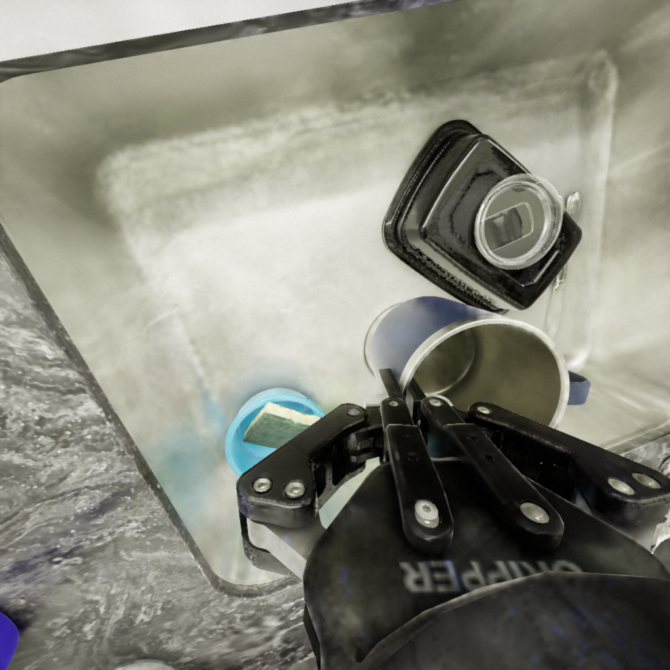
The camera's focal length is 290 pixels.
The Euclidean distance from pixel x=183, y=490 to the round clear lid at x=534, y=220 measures 0.427 meters.
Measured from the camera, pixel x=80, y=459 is 0.191 meters away.
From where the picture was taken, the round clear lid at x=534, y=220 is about 0.299 meters away.
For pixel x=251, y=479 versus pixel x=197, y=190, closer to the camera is pixel x=251, y=479.
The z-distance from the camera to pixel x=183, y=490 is 0.258 meters.
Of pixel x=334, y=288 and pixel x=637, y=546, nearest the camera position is pixel x=637, y=546.
